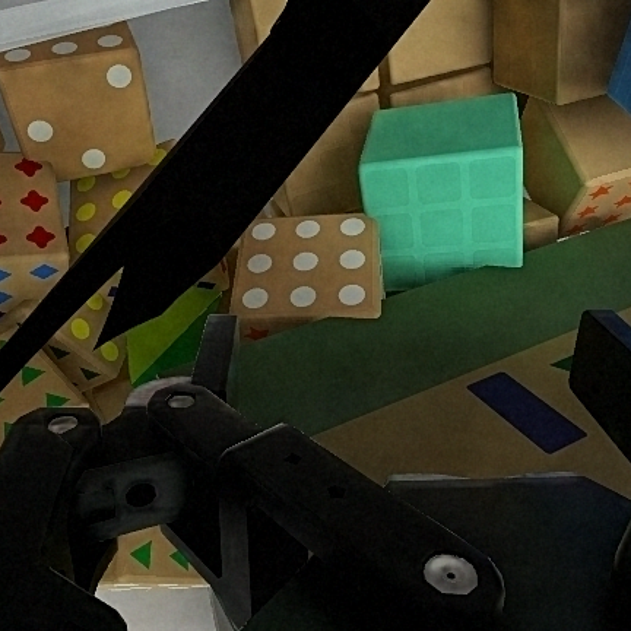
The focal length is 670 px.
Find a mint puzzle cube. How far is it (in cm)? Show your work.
Position in the image: (436, 174)
Opposite edges: (362, 204), (522, 182)
Size in the image = sqrt((522 - 362)^2 + (204 - 182)^2) = 162 px
Real size ≈ 5.9 cm
Distance = focal length * real size / size in the image = 670 * 5.9 / 162 = 24.4 cm
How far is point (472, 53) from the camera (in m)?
0.317
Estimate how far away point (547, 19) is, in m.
0.270
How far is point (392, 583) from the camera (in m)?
0.073
